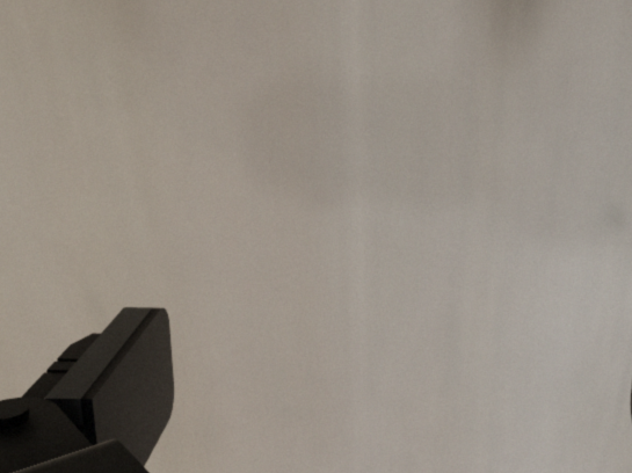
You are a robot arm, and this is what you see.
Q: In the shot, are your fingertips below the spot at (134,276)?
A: Yes.
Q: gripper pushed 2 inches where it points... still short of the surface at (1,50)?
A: Yes.
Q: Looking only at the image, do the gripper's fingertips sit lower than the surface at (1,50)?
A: Yes.
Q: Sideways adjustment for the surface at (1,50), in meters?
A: Left 0.108 meters.
